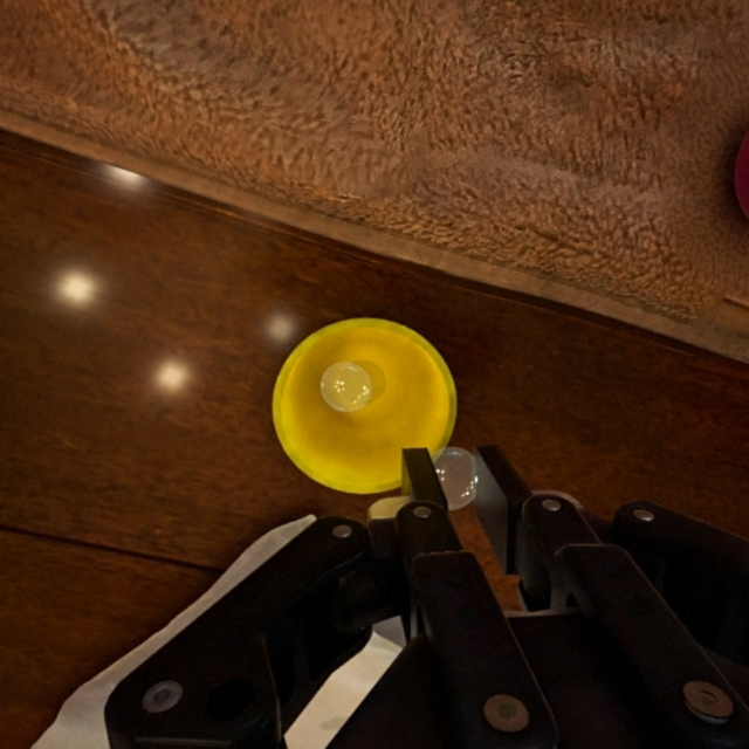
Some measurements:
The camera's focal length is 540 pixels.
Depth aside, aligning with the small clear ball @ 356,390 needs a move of 1.1 in to the left and 0.7 in up.
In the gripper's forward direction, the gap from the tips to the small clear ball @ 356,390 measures 1.5 in.
